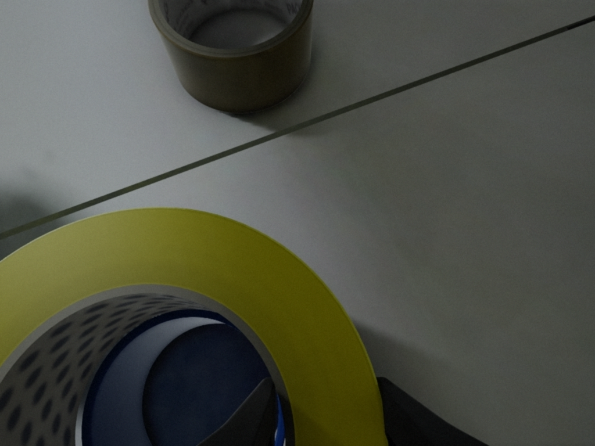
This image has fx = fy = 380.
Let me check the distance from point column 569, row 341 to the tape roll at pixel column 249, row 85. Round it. The distance is about 21 centimetres.
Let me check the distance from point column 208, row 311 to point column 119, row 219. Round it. The distance is about 5 centimetres.
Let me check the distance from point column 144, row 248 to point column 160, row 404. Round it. The distance is about 11 centimetres.
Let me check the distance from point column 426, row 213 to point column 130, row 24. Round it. The distance is about 23 centimetres.
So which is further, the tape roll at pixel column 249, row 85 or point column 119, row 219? My answer is the tape roll at pixel column 249, row 85.
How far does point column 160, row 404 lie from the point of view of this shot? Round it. It's about 18 centimetres away.
